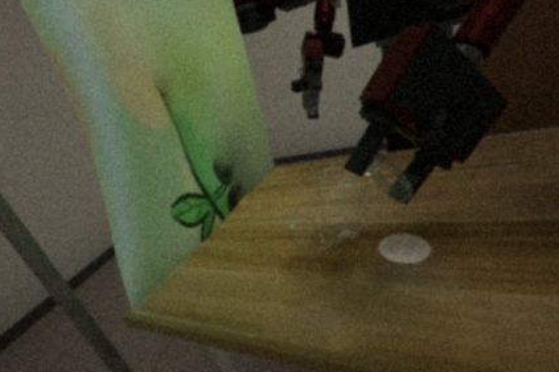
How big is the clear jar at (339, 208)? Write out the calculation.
Physical span: about 16.9 cm
Endpoints: (292, 237), (402, 171)
Apparent span = sqrt((402 - 292)^2 + (237 - 171)^2) = 128 px
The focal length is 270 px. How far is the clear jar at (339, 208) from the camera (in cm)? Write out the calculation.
Distance = focal length * physical span / apparent span = 270 * 16.9 / 128 = 35.6 cm
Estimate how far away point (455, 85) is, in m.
0.288
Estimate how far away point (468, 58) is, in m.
0.287
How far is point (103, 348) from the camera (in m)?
0.414
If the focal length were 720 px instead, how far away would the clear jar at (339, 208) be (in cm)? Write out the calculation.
Distance = focal length * physical span / apparent span = 720 * 16.9 / 128 = 95.1 cm
